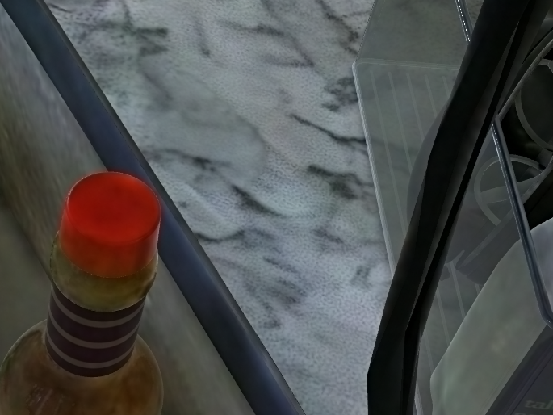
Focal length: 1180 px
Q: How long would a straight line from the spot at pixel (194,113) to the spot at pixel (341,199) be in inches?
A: 3.2
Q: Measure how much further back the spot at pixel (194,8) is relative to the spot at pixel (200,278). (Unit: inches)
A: 9.8
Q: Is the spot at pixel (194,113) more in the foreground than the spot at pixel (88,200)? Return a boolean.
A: false
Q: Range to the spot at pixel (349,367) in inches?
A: 19.2
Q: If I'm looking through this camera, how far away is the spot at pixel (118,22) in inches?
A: 23.2
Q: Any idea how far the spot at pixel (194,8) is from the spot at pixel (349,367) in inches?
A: 8.6
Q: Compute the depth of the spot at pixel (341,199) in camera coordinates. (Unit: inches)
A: 21.5
